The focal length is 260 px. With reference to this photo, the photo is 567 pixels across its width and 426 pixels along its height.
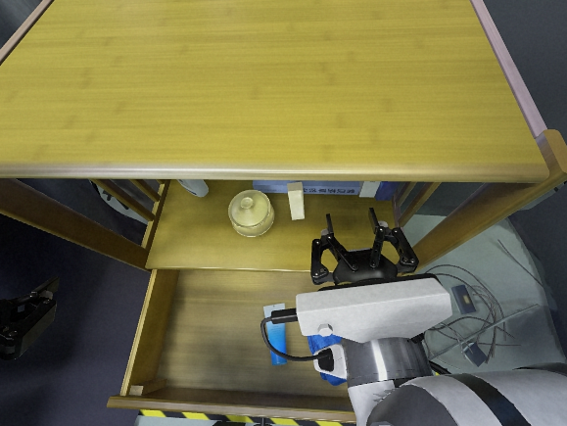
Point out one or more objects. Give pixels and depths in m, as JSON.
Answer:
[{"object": "cream crockery", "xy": [249, 211], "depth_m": 0.560}, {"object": "slim white carton", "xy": [293, 198], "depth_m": 0.529}]

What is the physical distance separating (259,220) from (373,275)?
29.1 cm

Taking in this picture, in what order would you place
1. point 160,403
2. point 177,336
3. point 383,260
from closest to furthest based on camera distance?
point 383,260, point 160,403, point 177,336

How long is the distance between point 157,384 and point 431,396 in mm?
609

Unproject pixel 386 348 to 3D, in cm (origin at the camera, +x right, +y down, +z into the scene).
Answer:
(10.1, 13.3, 25.4)

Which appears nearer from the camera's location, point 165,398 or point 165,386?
point 165,398

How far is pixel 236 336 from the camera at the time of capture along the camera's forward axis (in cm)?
64.7

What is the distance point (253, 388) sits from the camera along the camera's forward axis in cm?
59.8

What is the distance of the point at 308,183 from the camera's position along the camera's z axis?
620 mm

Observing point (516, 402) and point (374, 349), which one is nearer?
point (516, 402)

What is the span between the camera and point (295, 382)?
59.4 cm

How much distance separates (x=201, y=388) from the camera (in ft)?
1.996

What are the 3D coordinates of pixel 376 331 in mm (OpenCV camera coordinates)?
(91, 115, 251)

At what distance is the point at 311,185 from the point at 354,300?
0.409 m

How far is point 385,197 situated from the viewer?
60.8 cm

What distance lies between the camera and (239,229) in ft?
1.994

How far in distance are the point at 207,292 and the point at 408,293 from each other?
1.905 feet

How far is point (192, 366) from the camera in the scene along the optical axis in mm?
629
